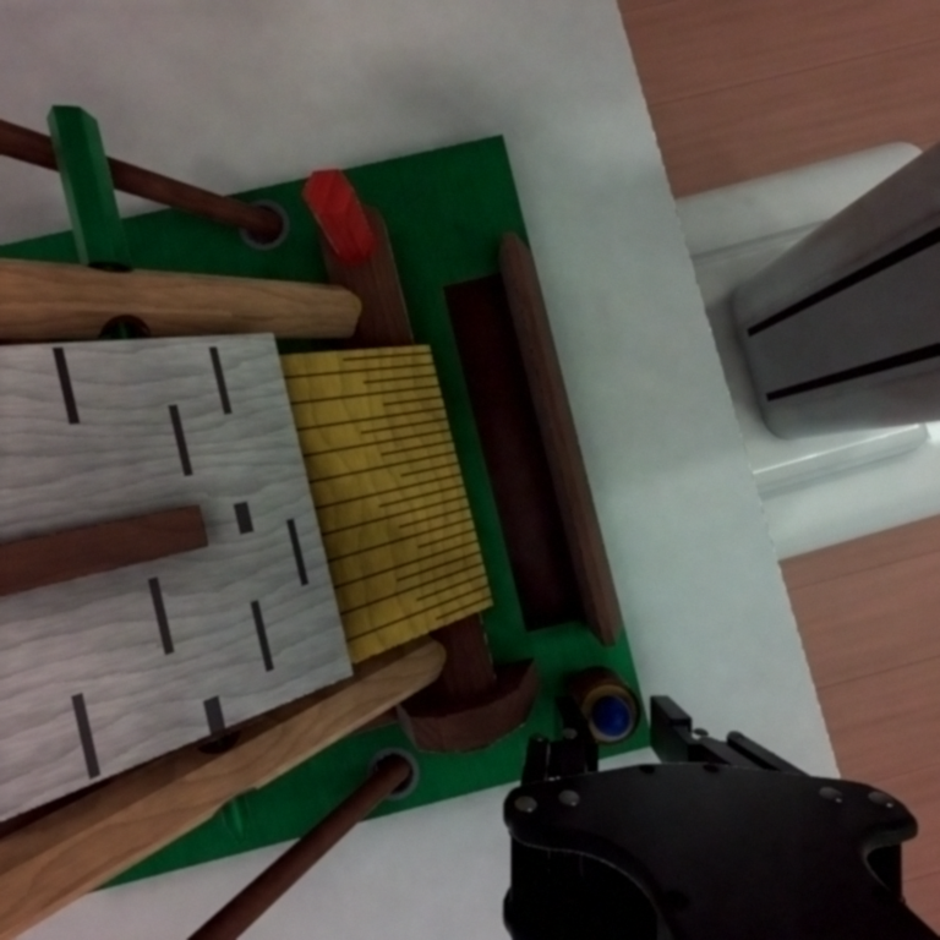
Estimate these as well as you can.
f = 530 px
<question>Give the horizontal offset in the image from the fingertips to the point at [184, 903].</question>
<answer>Just about 165 mm to the left.</answer>
<question>how much distance between gripper fingers and the point at [541, 137]</question>
<answer>Roughly 236 mm.</answer>
<question>How far sideways must you move the gripper to be aligned with the point at [110, 890]?</question>
<answer>I'd say 194 mm to the left.</answer>
